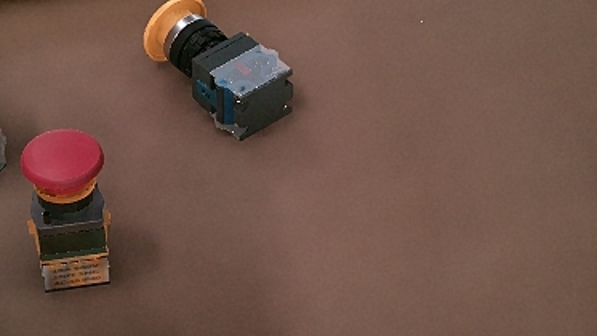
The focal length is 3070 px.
How far do you reckon the red button @ (x=72, y=200) is from the orange button @ (x=184, y=32)?
0.16 metres
What's the 3D distance the surface at (x=144, y=122) to the surface at (x=421, y=160)?
0.14 metres
what is distance of the red button @ (x=72, y=200) to the camera
1.42 metres
